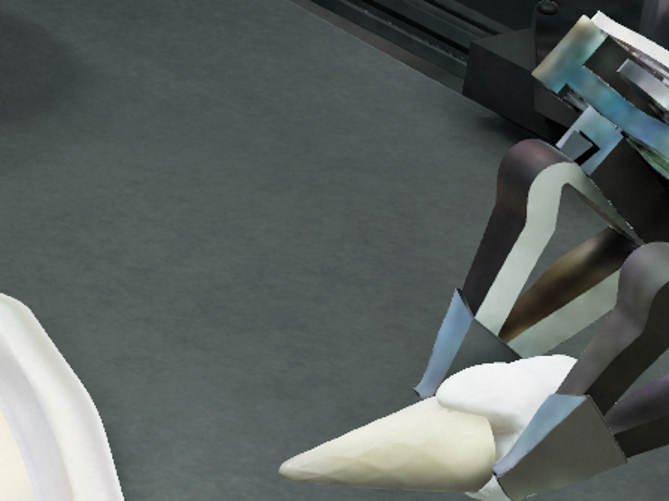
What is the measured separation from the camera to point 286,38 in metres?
1.270

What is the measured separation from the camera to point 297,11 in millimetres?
1298

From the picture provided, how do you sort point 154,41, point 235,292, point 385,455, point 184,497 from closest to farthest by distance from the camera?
point 385,455 → point 184,497 → point 235,292 → point 154,41

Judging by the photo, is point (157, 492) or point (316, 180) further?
point (316, 180)

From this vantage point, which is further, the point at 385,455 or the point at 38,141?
the point at 38,141

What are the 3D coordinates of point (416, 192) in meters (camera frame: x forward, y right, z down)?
(1.154, 0.029, -0.021)

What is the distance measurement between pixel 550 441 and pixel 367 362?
186 mm

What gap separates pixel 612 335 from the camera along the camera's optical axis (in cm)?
84.3

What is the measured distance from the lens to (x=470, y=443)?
2.829 feet

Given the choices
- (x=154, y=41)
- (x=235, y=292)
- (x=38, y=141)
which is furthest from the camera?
(x=154, y=41)

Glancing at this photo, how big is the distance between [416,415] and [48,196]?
0.277 meters

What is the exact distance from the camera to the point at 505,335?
90.2 centimetres

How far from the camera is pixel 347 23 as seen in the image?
1.296 meters

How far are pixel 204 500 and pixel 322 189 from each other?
23.1 centimetres

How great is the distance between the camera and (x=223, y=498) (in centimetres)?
93.8

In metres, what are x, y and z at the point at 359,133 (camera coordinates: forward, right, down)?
(1.194, 0.009, -0.043)

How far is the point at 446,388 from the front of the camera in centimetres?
86.5

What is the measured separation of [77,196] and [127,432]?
16.4 cm

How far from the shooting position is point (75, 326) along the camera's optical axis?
102.3 cm

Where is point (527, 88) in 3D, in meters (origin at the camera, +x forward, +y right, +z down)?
(1.186, 0.070, -0.059)

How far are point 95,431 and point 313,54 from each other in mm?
347

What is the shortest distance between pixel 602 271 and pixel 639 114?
0.049 metres

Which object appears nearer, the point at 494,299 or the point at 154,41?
the point at 494,299
